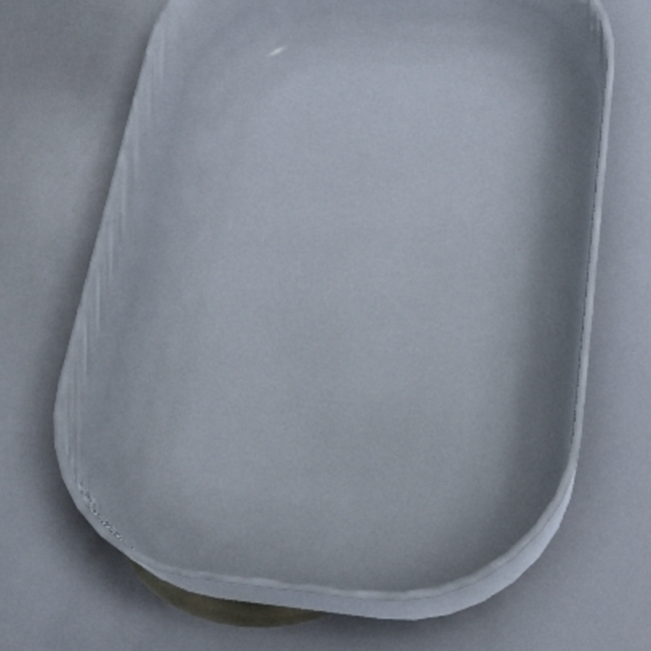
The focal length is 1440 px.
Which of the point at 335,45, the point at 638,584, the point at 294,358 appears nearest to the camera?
the point at 638,584

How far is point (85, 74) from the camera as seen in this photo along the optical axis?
25.8 centimetres

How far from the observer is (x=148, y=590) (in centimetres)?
23.8

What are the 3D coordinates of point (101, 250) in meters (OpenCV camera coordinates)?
(-0.036, -0.012, 0.233)

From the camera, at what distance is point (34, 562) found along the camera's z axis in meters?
0.234

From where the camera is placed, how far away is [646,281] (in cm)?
24.7

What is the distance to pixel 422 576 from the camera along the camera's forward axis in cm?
22.9

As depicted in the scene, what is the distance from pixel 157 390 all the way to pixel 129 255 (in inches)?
0.94

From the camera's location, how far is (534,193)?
0.254m

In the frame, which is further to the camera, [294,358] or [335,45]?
[335,45]

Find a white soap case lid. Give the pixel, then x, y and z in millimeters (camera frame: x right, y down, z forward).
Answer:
[294,266], at (-6, -10, 256)

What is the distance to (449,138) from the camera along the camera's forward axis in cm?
26.2

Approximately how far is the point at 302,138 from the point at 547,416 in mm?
71

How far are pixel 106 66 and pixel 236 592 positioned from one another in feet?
0.333

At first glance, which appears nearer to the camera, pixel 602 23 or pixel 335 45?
pixel 602 23

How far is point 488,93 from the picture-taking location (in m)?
0.264

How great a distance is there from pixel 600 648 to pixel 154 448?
8.0 cm

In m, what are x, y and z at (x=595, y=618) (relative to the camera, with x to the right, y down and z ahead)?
(0.041, 0.045, 0.222)
